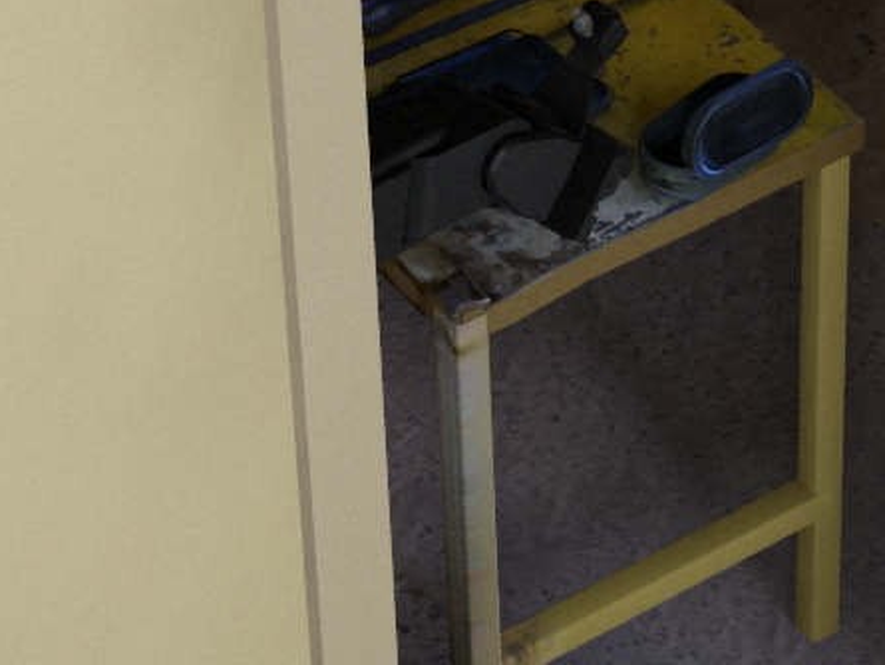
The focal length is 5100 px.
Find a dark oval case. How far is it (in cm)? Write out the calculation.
Pixel: (701, 156)
Endpoints: (644, 181), (809, 71)
Apparent size = sqrt((809 - 644)^2 + (181 - 71)^2) = 198 px
Actual size: about 12.9 cm
Depth = focal length * actual size / apparent size = 5100 * 12.9 / 198 = 332.3 cm
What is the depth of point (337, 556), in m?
2.19
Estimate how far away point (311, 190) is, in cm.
205.7
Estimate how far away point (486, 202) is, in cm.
307.8
